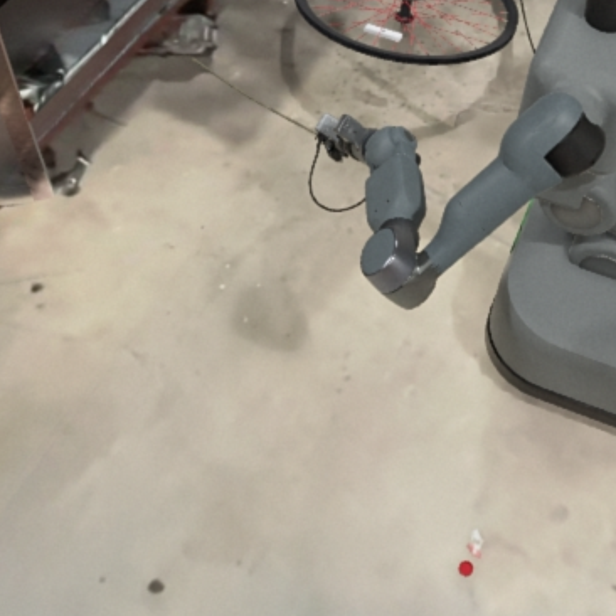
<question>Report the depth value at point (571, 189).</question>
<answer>1.84 meters</answer>
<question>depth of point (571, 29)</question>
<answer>1.63 meters</answer>
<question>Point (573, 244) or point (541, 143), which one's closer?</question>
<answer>point (541, 143)</answer>
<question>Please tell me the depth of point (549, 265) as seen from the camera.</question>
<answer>2.03 meters</answer>
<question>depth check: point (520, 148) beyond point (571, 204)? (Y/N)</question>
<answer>N</answer>
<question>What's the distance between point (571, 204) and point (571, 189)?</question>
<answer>0.04 meters</answer>
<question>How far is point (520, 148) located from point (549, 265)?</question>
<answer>0.51 meters</answer>
